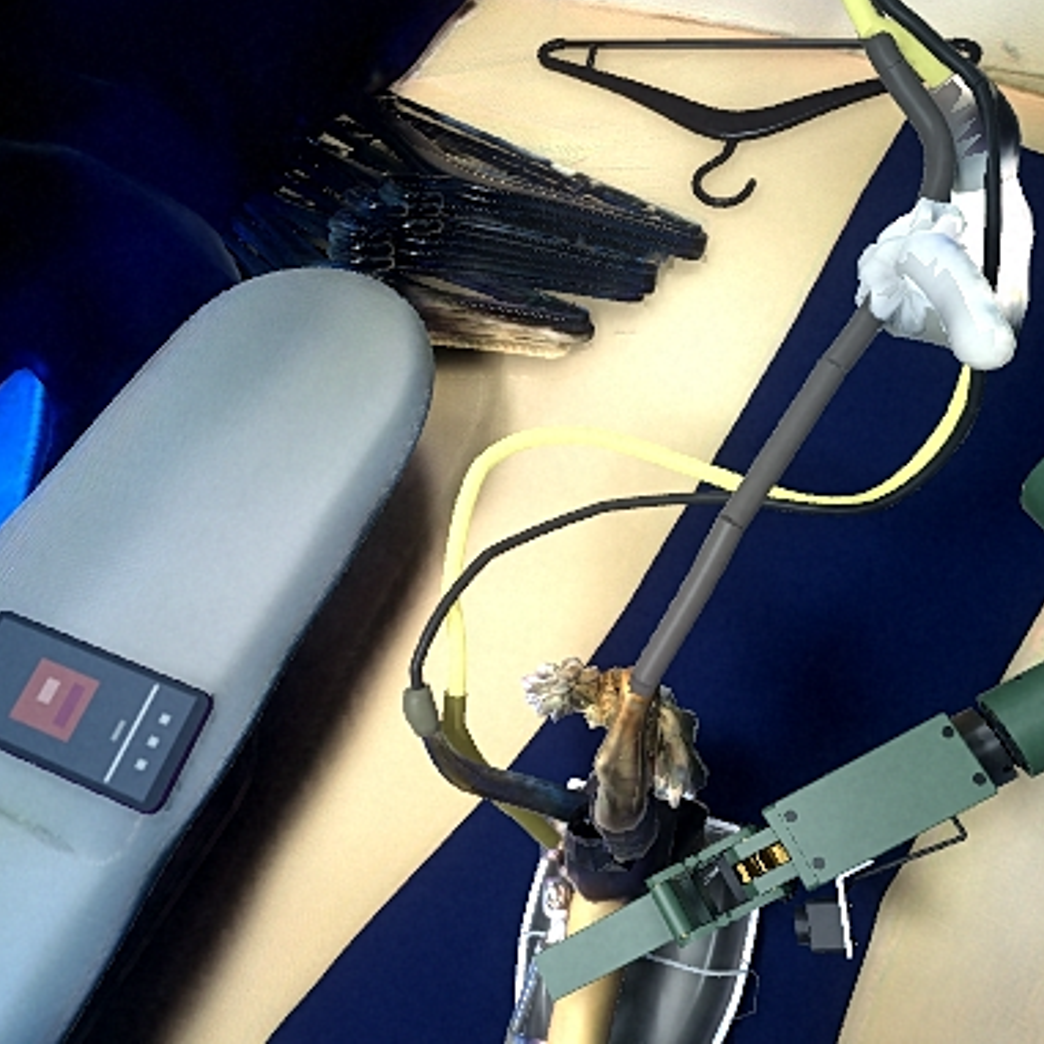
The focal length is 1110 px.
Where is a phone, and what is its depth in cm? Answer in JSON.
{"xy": [42, 691], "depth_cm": 64.9}
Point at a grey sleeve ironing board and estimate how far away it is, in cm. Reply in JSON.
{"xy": [198, 505], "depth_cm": 71.7}
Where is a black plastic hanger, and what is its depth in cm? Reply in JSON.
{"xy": [705, 119], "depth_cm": 93.7}
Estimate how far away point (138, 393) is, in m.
0.758
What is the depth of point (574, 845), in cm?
50.3
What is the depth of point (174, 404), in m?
0.750
